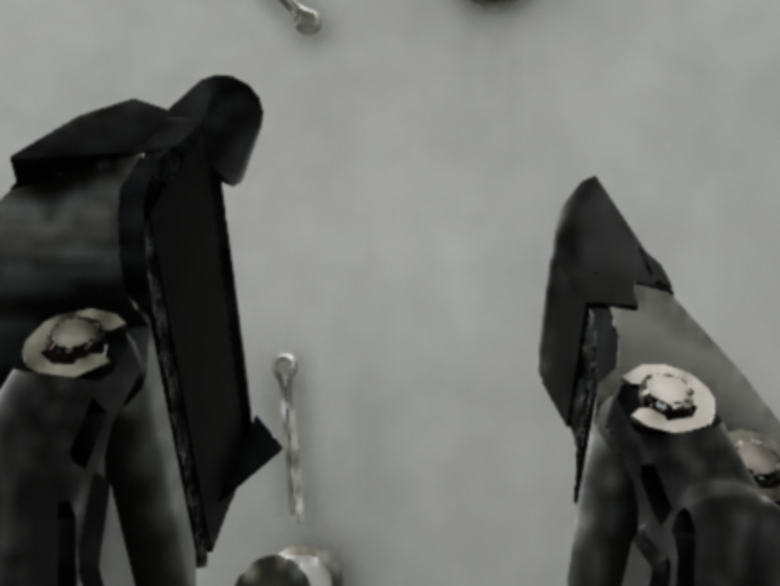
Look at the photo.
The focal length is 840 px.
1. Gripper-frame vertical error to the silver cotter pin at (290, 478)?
Just 3.8 in down.
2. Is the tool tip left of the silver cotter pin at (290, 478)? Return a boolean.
False
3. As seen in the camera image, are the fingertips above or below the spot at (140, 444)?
In the camera image, the fingertips are above the spot at (140, 444).
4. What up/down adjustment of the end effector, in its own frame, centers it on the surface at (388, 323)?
3.1 in down.
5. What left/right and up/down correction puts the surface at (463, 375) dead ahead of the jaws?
Move 0.6 in to the right and 3.4 in down.
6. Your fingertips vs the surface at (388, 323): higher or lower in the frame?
In the frame, the fingertips appear higher than the surface at (388, 323).
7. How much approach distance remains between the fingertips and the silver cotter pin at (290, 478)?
About 1.1 in, forward only.
